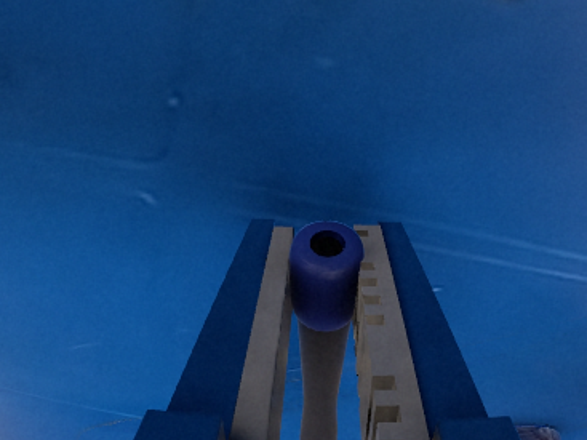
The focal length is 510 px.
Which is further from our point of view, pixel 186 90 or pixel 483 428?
pixel 186 90

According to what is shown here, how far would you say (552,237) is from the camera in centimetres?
9.2

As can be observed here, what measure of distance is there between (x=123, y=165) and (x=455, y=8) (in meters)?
0.06

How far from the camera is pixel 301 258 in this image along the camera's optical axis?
2.49 inches

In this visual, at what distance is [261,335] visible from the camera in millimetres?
51

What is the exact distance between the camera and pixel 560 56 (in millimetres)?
65

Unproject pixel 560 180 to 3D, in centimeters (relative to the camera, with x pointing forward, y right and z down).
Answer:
(8.2, 4.7, -0.8)

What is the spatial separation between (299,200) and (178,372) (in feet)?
0.26

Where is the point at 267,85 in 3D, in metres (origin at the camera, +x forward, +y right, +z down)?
(0.073, -0.004, -0.020)

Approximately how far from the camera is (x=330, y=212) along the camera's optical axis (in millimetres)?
91

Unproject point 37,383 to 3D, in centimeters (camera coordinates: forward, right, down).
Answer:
(15.8, -9.2, 5.7)

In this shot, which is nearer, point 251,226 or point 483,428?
point 483,428

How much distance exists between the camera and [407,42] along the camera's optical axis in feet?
0.22

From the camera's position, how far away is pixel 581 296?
0.11 m

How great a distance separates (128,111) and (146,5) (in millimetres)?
19

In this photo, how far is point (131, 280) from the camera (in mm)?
109

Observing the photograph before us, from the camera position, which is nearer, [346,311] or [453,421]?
[453,421]

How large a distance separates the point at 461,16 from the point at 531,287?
0.220ft

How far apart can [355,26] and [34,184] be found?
66 mm

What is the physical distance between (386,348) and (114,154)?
0.192 ft

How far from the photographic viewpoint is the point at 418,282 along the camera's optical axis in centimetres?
5.9
